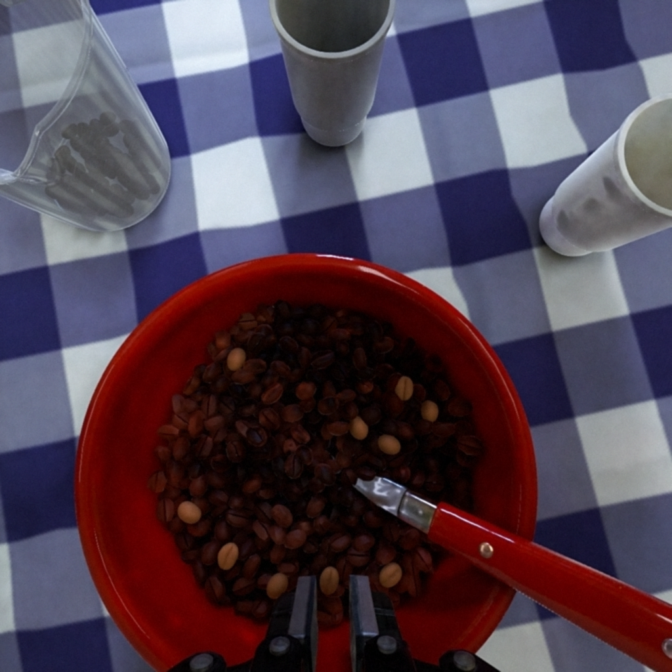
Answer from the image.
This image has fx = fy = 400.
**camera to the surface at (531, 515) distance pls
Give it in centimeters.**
Around 13.9 centimeters.

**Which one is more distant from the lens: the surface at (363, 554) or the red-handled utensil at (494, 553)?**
The surface at (363, 554).

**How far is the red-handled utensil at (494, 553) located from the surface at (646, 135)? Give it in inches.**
Around 6.6 inches.

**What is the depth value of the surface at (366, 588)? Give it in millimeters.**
Around 134 millimeters.

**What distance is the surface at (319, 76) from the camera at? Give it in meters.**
Around 0.151 meters.

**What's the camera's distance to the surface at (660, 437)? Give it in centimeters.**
Around 19.7 centimeters.

